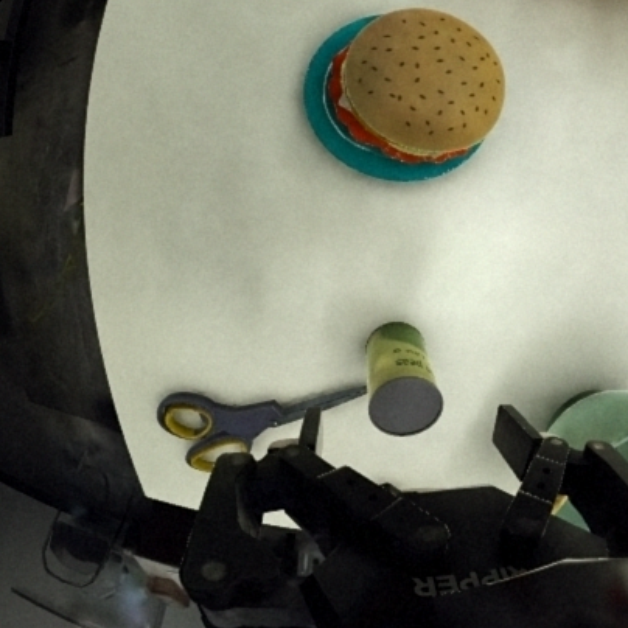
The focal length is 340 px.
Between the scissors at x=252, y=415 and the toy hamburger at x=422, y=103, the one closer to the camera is the toy hamburger.
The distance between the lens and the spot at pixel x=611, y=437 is 6.1 inches.
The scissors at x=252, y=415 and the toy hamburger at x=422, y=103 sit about 9.3 inches from each other.
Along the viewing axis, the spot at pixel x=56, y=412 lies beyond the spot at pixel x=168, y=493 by 43.2 inches.
